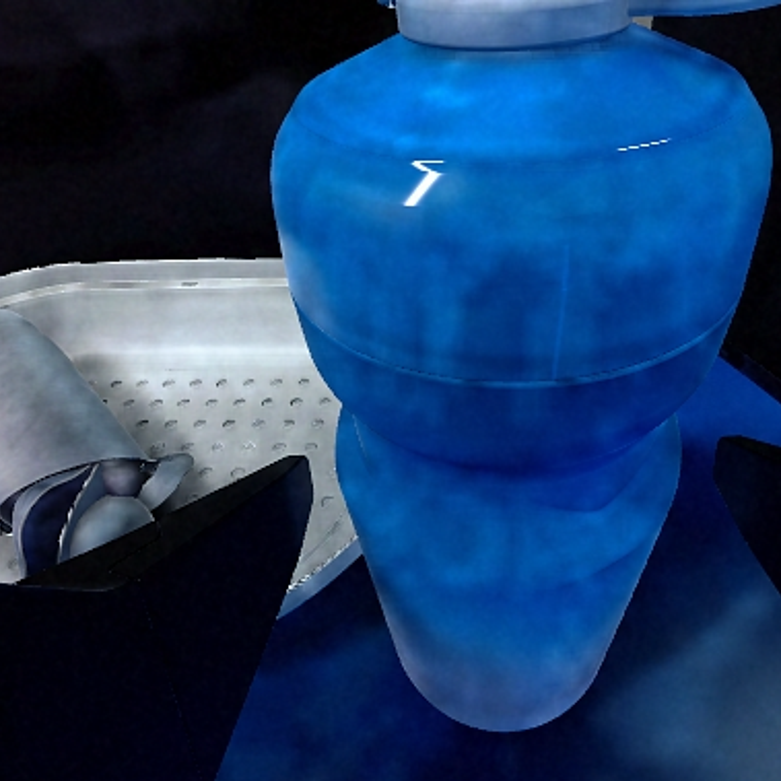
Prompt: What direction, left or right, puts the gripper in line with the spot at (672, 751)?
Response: right

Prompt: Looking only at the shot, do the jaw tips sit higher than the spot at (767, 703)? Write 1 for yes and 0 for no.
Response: 1

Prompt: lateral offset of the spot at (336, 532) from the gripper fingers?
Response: 2.5 in left

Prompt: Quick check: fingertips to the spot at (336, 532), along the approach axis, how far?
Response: 3.7 in

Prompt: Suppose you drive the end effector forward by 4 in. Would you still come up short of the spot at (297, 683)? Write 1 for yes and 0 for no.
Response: 0

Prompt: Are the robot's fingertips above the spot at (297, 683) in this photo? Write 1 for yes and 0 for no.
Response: 1

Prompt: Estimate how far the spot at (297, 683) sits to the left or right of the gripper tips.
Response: 2.7 in left

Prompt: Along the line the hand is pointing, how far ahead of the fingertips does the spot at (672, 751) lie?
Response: 0.7 in

